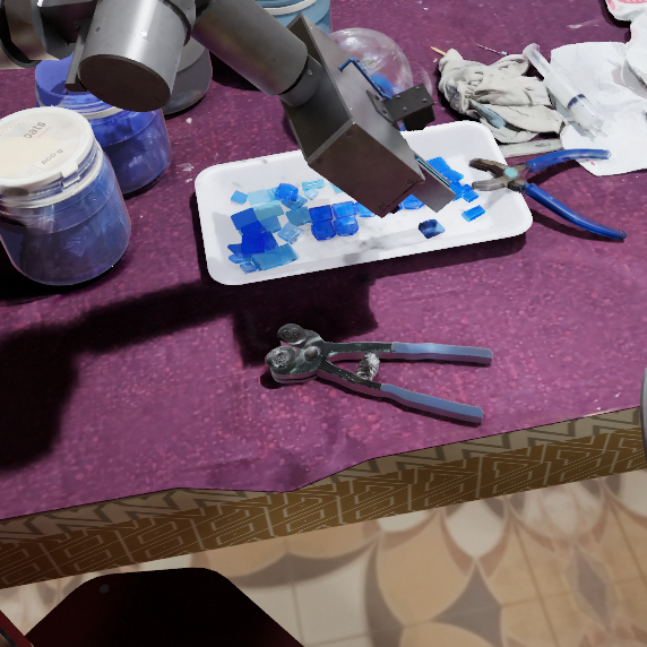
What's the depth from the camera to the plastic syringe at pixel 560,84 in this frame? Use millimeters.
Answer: 865
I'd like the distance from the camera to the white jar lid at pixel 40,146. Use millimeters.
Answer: 714
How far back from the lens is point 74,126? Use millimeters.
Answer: 728
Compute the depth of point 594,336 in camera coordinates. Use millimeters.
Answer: 696
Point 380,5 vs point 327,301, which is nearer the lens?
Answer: point 327,301
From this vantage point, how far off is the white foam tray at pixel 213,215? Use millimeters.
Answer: 792
